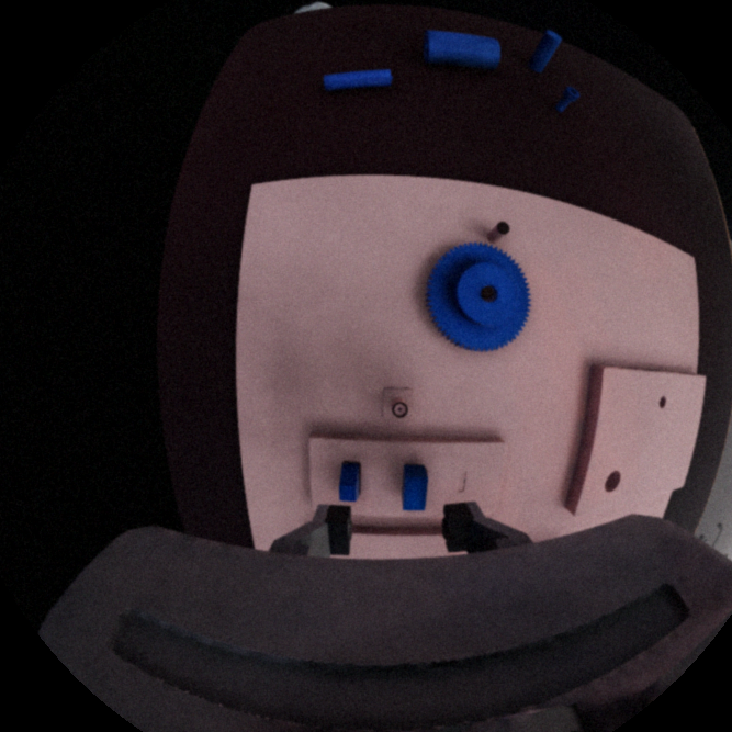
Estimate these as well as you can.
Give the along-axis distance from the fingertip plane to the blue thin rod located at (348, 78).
0.04 meters
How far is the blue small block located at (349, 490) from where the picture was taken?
0.15 meters
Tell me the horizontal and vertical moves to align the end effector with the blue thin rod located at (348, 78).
0.03 meters to the left, 0.28 meters up
